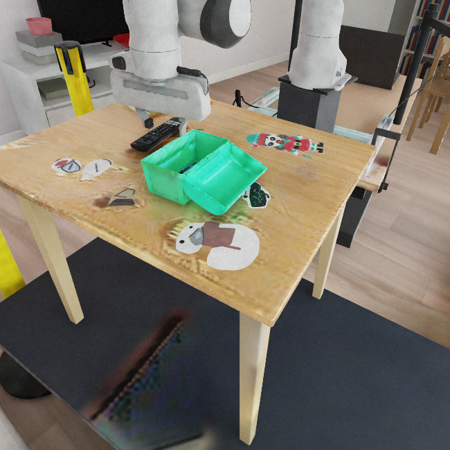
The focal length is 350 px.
Question: Quick check: width of the green container near <223, 181>?
A. 0.08 metres B. 0.17 metres C. 0.33 metres D. 0.04 metres
Answer: B. 0.17 metres

Question: Which is nearer in depth, the pink container near <33, 25> or the black remote control near <156, 136>?
A. the pink container B. the black remote control
Answer: B. the black remote control

Question: checking depth order, the green container near <223, 181> or the dark grey book near <34, 41> nearer the camera?
A. the green container B. the dark grey book
Answer: A. the green container

